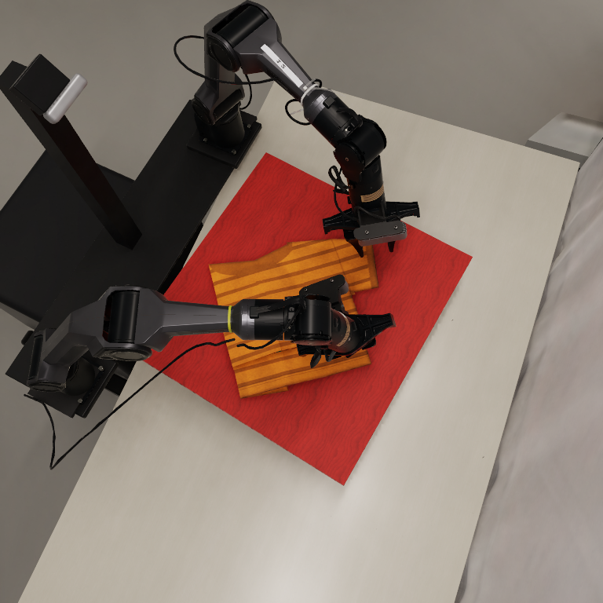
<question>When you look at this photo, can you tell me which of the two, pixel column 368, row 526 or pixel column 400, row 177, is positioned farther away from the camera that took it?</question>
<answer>pixel column 400, row 177</answer>
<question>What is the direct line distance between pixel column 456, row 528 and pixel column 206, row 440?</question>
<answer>roughly 0.478 meters</answer>
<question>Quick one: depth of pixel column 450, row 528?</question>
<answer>roughly 1.098 meters</answer>
